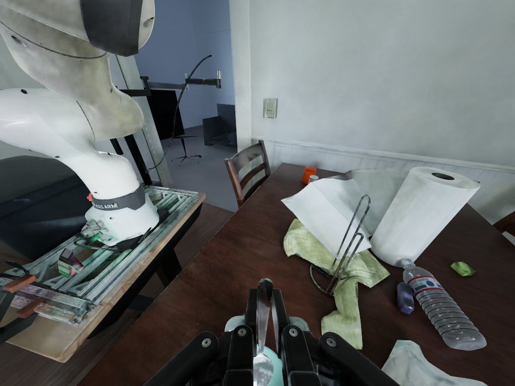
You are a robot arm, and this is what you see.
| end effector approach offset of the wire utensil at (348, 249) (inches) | 7.2 |
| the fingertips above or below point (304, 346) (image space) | above |
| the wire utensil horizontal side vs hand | right |
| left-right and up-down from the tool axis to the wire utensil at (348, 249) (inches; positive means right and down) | (6.9, 1.3) |
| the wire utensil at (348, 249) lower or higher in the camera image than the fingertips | higher |
